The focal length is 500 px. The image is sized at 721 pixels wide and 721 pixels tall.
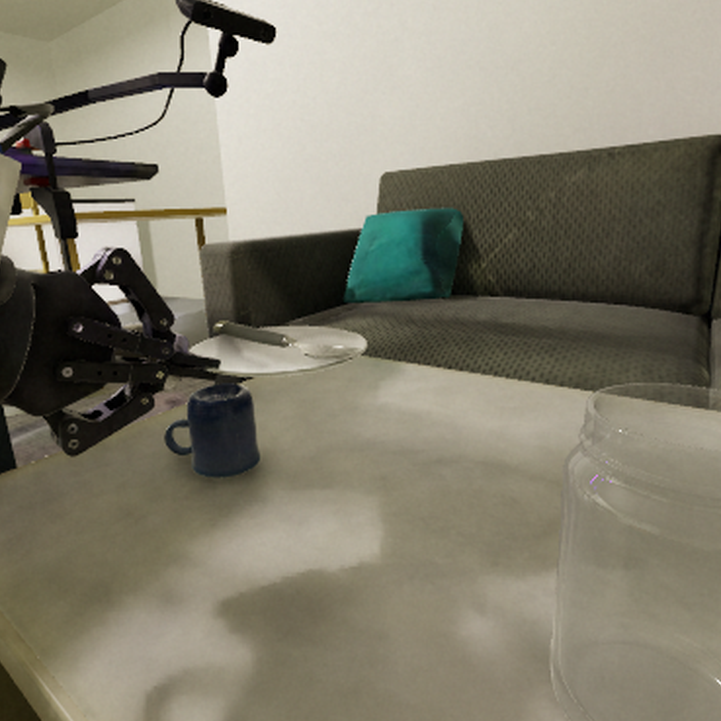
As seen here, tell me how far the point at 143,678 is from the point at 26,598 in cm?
10.8

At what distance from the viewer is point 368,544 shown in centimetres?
33.7

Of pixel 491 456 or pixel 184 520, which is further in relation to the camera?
pixel 491 456

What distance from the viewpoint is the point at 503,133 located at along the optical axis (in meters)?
1.381

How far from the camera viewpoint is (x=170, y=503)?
15.20 inches

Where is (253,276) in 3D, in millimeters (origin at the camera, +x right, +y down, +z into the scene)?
(-234, -182, 1043)

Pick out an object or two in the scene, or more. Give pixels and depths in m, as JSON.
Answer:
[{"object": "clear jar", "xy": [675, 503], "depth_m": 0.171}, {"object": "blue mug", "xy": [213, 454], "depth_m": 0.416}, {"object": "teal cushion", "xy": [405, 272], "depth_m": 1.150}, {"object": "spoon", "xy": [249, 335], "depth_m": 0.397}]

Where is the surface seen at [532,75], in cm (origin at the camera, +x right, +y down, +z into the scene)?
(43.9, -74.1, 130.6)

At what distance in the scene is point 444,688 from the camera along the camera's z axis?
23.8 centimetres

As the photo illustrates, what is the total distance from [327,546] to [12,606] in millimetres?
192

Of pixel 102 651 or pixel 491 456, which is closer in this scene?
pixel 102 651

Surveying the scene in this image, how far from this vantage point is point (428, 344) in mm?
850

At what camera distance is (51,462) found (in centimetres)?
45.6

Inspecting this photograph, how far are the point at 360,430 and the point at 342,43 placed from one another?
1.506 metres

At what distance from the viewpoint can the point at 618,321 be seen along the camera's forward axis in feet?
3.068

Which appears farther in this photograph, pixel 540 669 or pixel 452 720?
pixel 540 669

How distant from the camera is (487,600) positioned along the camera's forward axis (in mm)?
290

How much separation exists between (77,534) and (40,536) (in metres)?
0.027
